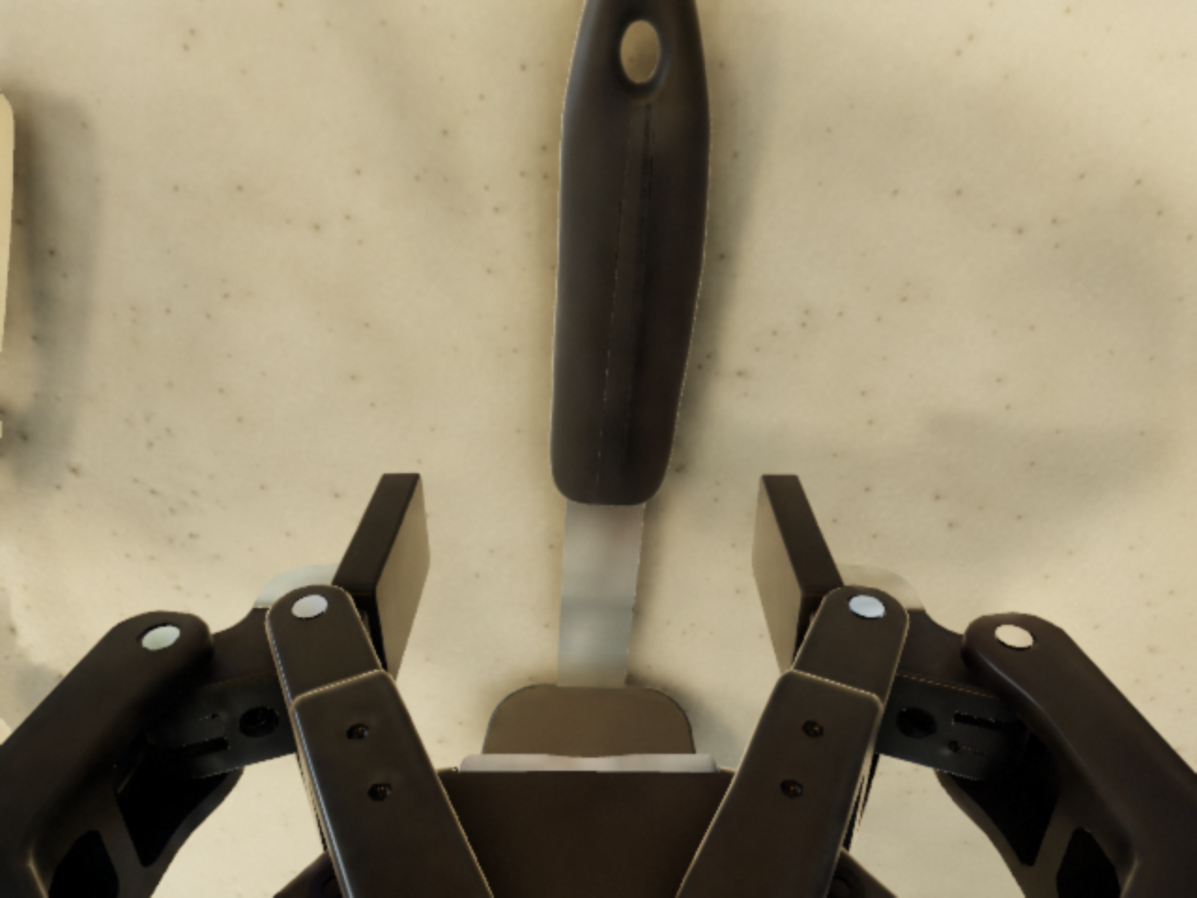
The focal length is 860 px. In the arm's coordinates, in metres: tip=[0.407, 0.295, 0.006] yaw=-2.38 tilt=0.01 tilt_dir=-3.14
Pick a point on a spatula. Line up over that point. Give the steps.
Spatula: pixel (610, 262)
Going straight down, the gripper lands at: (590, 422)
Error right in the image ≈ 0.005 m
Error up in the image ≈ 0.038 m
Image right, in the arm's axes = (cos(yaw), sin(yaw)) = (cos(-2.38), sin(-2.38)) = (-0.724, -0.690)
Image up, in the arm's axes = (-sin(yaw), cos(yaw)) = (0.690, -0.724)
Move = error right × image right + error up × image up = 0.005 × (-0.724, -0.690) + 0.038 × (0.690, -0.724) = (0.023, -0.031) m
New position = tip + move = (0.407, 0.295) + (0.023, -0.031) = (0.430, 0.264) m
Distance to move = √(0.023² + (-0.031)²) = 0.039 m
Lined up already (within 0.02 m)? 0.039 ≥ 0.02, so no
